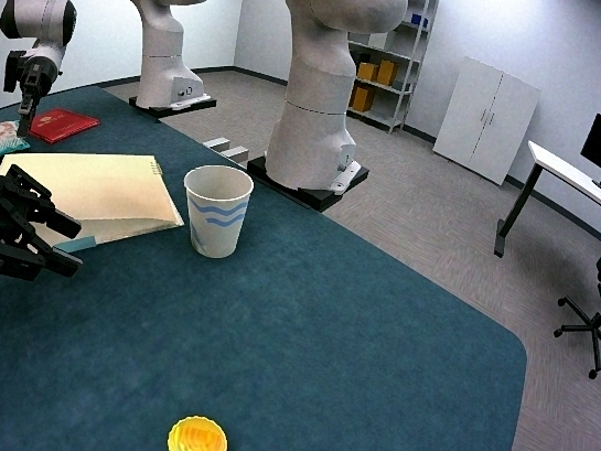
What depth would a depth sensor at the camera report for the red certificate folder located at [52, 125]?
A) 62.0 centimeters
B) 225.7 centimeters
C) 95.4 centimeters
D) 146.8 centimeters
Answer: A)
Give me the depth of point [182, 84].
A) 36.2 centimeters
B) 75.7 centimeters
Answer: B)
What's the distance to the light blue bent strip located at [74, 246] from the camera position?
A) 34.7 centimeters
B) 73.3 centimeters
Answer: A)
